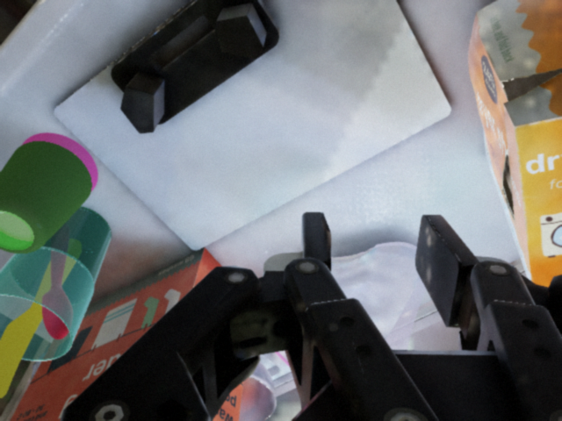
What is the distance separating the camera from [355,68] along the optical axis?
397mm

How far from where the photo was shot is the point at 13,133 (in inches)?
17.79

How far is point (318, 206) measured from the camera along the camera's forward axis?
48.9 centimetres

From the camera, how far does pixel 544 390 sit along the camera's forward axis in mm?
79

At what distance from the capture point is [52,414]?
1.472 ft

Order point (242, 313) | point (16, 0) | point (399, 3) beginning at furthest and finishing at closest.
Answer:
point (16, 0)
point (399, 3)
point (242, 313)

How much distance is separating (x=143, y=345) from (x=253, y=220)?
0.409 meters

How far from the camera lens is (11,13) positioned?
1.184 m

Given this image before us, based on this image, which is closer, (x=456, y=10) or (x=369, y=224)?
(x=456, y=10)

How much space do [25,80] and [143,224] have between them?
7.02 inches

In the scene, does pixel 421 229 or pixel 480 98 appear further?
pixel 480 98

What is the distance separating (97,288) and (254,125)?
0.296 metres

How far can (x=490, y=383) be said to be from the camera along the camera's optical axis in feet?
0.295

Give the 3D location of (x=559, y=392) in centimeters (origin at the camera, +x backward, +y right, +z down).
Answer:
(-7.9, 4.6, 3.0)

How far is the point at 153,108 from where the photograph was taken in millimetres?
372

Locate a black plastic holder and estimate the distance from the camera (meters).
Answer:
[154,83], 0.381 meters

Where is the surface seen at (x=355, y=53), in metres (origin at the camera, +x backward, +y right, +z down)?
(-0.389, 0.061, -0.129)

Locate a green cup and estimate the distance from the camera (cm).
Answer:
[57,190], 41.1 cm

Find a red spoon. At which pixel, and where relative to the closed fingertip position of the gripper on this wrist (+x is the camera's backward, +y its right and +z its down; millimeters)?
[59, 332], offset (-222, -216, 91)

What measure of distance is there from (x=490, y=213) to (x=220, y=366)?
0.433 meters
